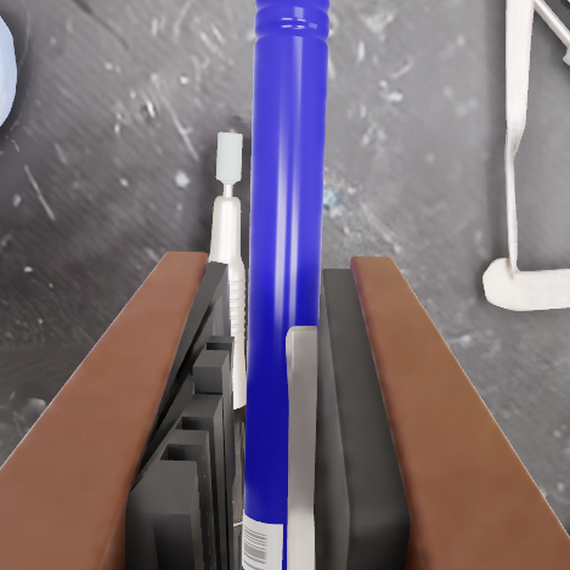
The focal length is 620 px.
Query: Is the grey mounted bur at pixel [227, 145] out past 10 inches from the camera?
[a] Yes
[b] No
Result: b
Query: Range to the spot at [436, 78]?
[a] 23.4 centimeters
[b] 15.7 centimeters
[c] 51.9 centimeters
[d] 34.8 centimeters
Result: b
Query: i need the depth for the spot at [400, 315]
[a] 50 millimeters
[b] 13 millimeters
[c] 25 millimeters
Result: a
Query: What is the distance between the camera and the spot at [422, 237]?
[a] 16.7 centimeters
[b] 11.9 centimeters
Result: a
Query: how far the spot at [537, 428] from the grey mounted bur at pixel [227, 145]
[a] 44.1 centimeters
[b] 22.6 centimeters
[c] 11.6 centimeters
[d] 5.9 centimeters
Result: c
